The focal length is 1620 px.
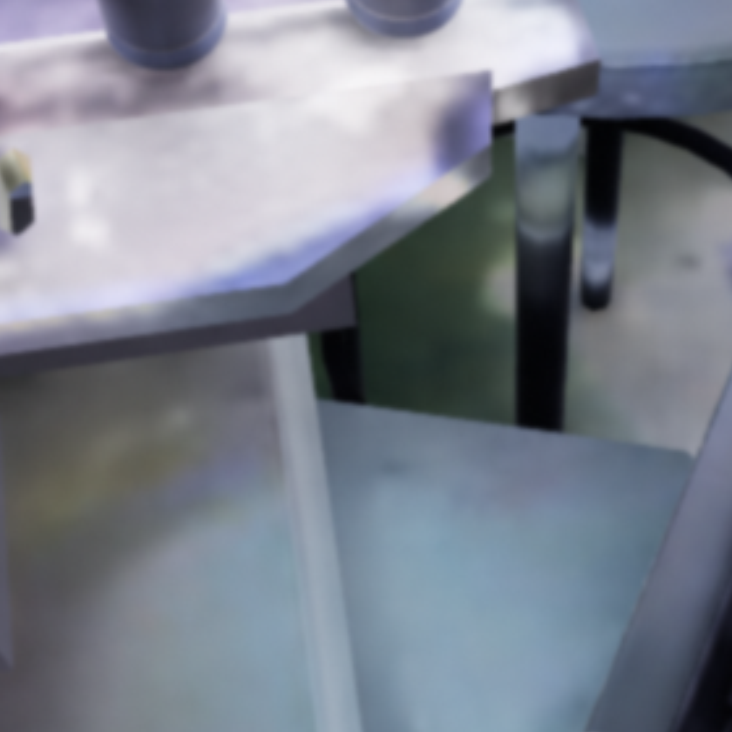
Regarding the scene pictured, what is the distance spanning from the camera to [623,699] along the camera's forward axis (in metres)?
0.30

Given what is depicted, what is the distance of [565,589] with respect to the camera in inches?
18.39

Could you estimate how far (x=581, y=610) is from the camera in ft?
1.52

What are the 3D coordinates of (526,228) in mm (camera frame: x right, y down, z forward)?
(58, -49, 592)

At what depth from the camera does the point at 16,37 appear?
0.18m

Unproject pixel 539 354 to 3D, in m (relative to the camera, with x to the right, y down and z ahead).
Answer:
(0.070, -0.005, 0.654)

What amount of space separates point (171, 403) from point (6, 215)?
128 mm

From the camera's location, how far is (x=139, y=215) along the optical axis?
16.5 cm

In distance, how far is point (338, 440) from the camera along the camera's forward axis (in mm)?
496

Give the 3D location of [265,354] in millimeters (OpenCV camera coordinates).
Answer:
(-19, -2, 303)

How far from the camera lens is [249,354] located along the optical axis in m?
0.30

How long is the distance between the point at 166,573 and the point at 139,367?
4.2 cm

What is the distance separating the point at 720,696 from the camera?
439mm

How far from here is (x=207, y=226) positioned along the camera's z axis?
0.538 feet

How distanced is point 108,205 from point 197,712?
0.12 m
